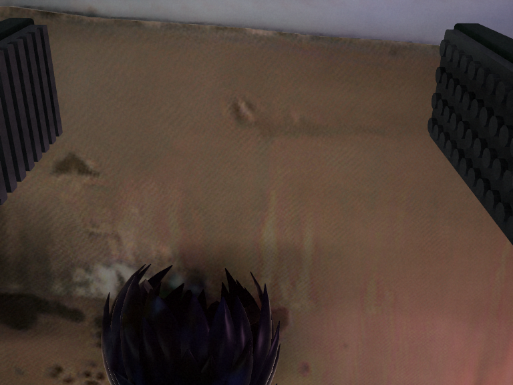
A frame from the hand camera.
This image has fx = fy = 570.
**Question:** How far must I push the gripper forward so the fingertips line up with the dark spiky ball? I need it in cm.
**Answer:** 0.8 cm

**Question:** distance from camera to the spot at pixel column 87, row 367? I need it in cm.
**Answer:** 23.2 cm

**Question:** Could you tell me how far to the left or right the dark spiky ball is from the fingers? I need it in cm.
**Answer:** Left 3.0 cm

